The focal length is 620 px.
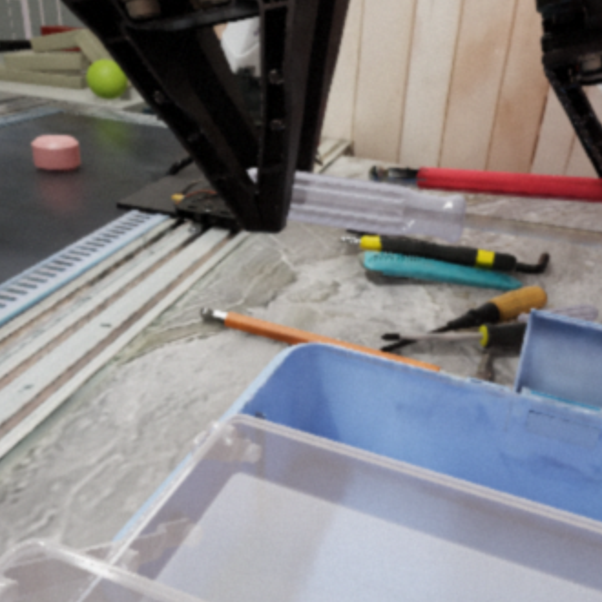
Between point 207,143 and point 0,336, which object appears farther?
point 0,336

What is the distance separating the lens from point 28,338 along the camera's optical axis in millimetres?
440

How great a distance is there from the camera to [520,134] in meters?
0.881

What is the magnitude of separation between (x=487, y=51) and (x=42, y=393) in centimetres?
74.2

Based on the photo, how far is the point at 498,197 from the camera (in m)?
0.760

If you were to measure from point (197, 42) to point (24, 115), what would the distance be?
0.907 meters

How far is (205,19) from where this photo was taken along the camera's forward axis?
0.539 ft

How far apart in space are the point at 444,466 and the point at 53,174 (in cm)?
61.3

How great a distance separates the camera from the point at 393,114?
93.1 centimetres

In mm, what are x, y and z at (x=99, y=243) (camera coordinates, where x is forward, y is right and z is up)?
(577, -179, 52)

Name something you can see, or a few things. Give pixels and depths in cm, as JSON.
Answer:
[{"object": "teal utility knife", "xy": [385, 259], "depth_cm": 53.5}, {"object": "small pink cylinder", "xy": [64, 152], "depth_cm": 74.1}]

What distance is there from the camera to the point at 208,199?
2.150 ft

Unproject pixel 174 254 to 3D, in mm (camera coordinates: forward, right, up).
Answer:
(586, -115, 44)

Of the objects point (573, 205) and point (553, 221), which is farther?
point (573, 205)

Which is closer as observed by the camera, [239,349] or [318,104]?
[318,104]

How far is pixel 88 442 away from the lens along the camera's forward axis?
0.352m

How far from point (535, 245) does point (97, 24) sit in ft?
1.788

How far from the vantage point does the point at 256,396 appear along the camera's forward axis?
27.3cm
